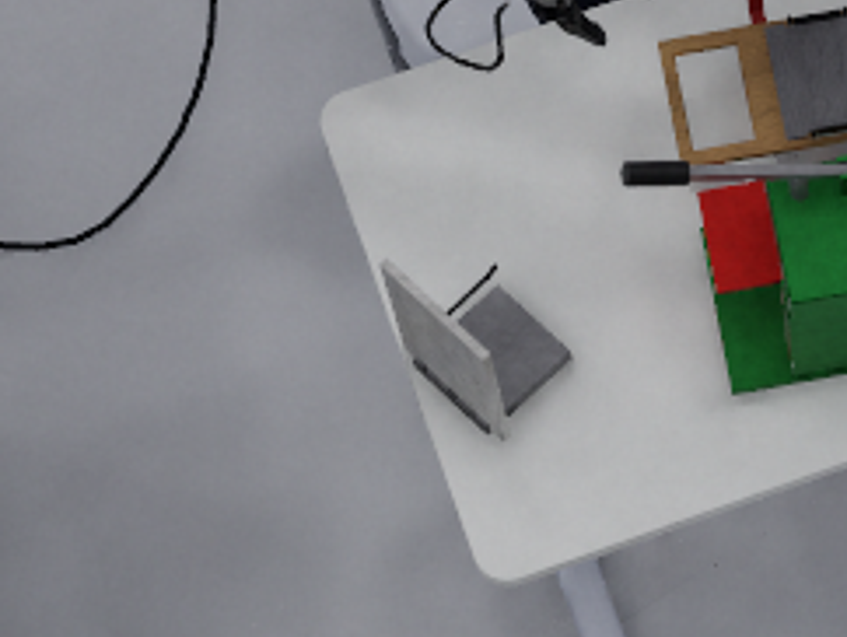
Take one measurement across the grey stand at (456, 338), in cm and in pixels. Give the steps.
Actual size ≈ 12.3 cm
Opposite edges: (419, 370), (510, 294)
Size in the image = √((510 − 419)² + (370 − 294)²) = 119 px
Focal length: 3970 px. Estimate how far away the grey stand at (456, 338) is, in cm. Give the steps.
Distance = focal length × actual size / size in the image = 3970 × 12.3 / 119 = 410.3 cm
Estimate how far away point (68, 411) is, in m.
4.836
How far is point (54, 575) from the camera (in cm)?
474.1
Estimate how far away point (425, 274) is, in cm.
414.8
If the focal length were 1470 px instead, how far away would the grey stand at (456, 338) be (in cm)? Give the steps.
Distance = focal length × actual size / size in the image = 1470 × 12.3 / 119 = 151.9 cm
